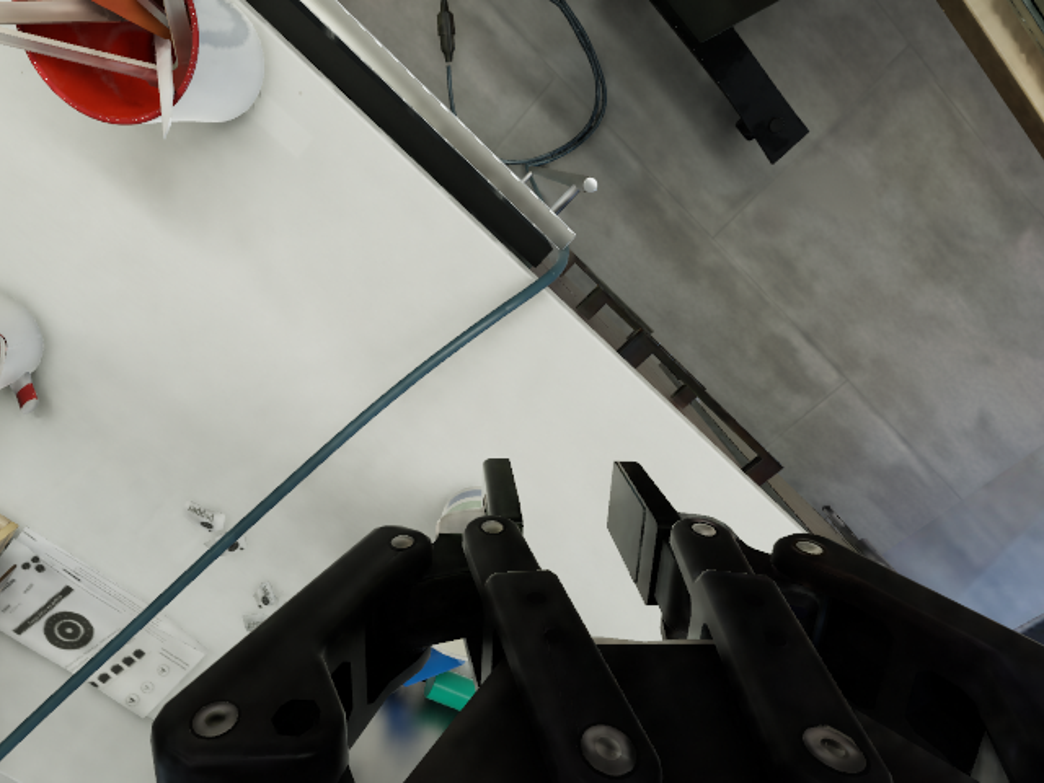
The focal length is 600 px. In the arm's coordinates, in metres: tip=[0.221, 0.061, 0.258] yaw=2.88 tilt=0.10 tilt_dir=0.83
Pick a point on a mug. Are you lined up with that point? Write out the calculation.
Mug: at (216, 23)
Spot straight below the gripper: (511, 287)
Error right in the image ≈ -0.166 m
Error up in the image ≈ 0.149 m
Image right, in the arm's axes = (cos(yaw), sin(yaw)) = (cos(2.88), sin(2.88)) = (-0.966, 0.259)
Image up, in the arm's axes = (-sin(yaw), cos(yaw)) = (-0.259, -0.966)
Move = error right * image right + error up * image up = -0.166 * (-0.966, 0.259) + 0.149 * (-0.259, -0.966) = (0.122, -0.187) m
New position = tip + move = (0.221, 0.061) + (0.122, -0.187) = (0.343, -0.126) m
Distance to move = sqrt(0.122^2 + (-0.187)^2) = 0.223 m
Lined up (within 0.02 m)? 0.223 >= 0.02, so no
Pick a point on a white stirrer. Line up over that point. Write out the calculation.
White stirrer: at (167, 72)
Spot straight below the gripper: (511, 287)
Error right in the image ≈ -0.185 m
Error up in the image ≈ 0.123 m
Image right, in the arm's axes = (cos(yaw), sin(yaw)) = (cos(2.88), sin(2.88)) = (-0.966, 0.259)
Image up, in the arm's axes = (-sin(yaw), cos(yaw)) = (-0.259, -0.966)
Move = error right * image right + error up * image up = -0.185 * (-0.966, 0.259) + 0.123 * (-0.259, -0.966) = (0.147, -0.167) m
New position = tip + move = (0.221, 0.061) + (0.147, -0.167) = (0.368, -0.106) m
Distance to move = sqrt(0.147^2 + (-0.167)^2) = 0.222 m
Lined up already (within 0.02 m)? 0.222 >= 0.02, so no
